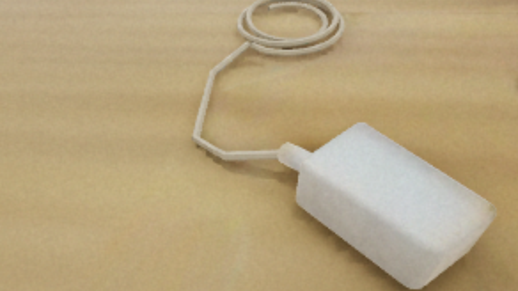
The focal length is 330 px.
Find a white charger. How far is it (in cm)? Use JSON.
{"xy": [362, 174], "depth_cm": 12.4}
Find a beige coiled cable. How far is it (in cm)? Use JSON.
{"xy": [318, 0], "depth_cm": 29.2}
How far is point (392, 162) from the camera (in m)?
0.13
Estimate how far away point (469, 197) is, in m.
0.11
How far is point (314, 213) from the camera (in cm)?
13.8
